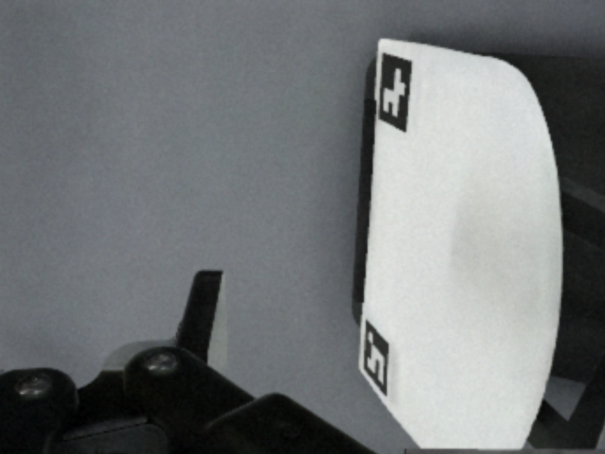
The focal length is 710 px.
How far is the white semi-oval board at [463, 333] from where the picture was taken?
0.187 meters
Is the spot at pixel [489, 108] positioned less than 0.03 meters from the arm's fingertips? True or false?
False
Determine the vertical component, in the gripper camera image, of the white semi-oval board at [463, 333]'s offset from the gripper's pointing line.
Down by 0.019 meters
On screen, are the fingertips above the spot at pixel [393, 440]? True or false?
True
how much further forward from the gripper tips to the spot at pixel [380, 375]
0.052 meters
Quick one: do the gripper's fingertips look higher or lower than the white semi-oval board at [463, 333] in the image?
Higher
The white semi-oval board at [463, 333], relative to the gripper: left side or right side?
Right
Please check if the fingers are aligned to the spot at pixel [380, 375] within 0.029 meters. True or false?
False
